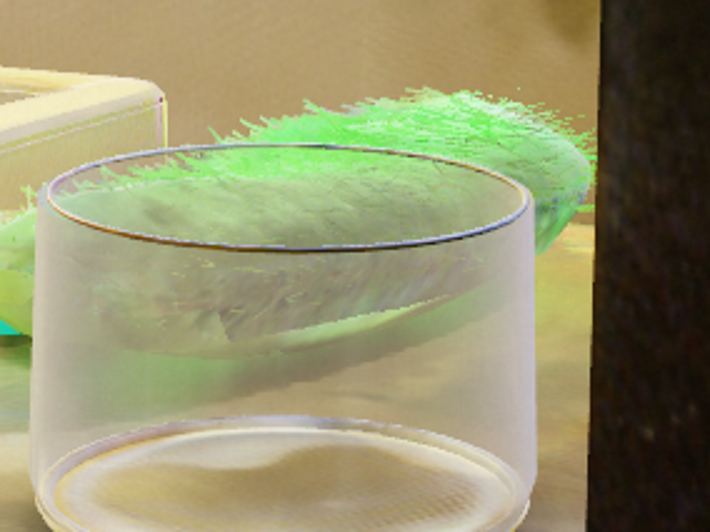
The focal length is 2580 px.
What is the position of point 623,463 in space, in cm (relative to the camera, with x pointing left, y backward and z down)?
(-3.5, -33.8, 2.6)

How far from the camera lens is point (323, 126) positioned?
0.76 meters

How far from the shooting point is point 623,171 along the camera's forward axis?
331 millimetres

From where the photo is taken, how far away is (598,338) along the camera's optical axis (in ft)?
1.11

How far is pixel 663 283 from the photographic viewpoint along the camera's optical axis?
32.7 centimetres

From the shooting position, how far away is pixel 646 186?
12.90 inches

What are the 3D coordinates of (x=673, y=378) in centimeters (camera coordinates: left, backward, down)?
(-4.0, -32.7, 1.4)

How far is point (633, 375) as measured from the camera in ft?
1.10

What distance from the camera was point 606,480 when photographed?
34.1 cm

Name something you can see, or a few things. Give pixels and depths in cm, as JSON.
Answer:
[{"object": "clear tub", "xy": [278, 385], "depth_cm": 52.1}]

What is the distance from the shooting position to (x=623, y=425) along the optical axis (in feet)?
1.11
